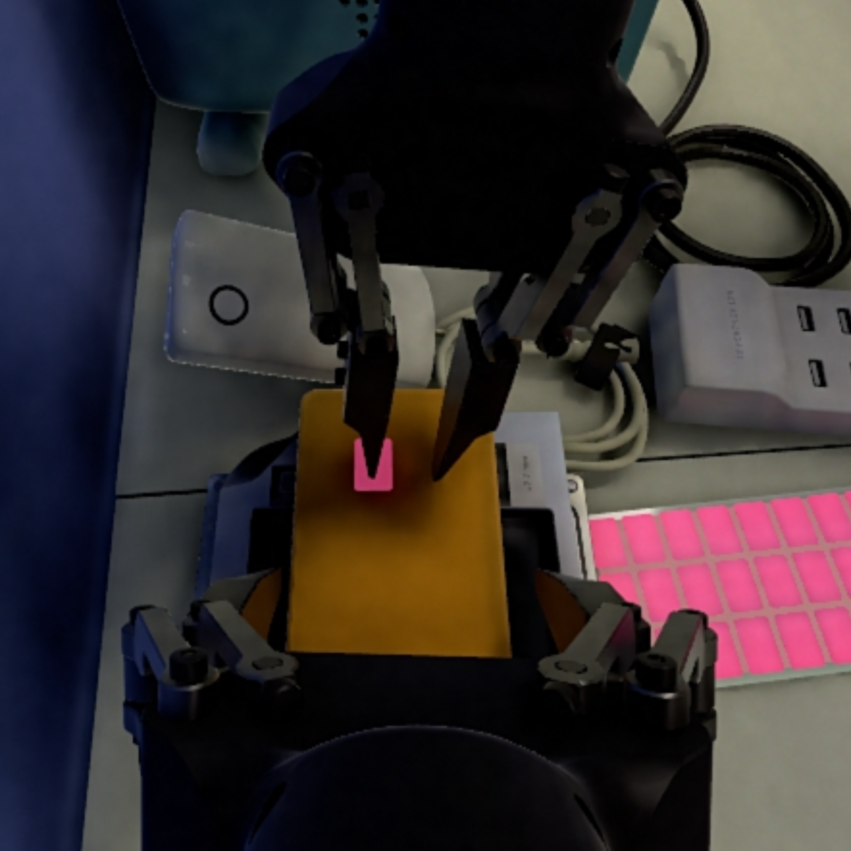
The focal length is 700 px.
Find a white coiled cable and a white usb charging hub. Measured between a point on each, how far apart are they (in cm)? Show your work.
White coiled cable: pixel (613, 351), depth ≈ 29.4 cm
White usb charging hub: pixel (722, 335), depth ≈ 27.7 cm
Difference across the image ≈ 3.8 cm
Depth difference = 29.4 - 27.7 = 1.7 cm
Straight-line distance = √(difference across the image² + depth difference²) = √(3.8² + 1.7²) = 4.2 cm
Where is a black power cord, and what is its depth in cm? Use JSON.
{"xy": [757, 149], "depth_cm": 35.8}
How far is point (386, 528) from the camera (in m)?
0.232
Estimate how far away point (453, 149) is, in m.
0.146
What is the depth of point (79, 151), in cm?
31.0
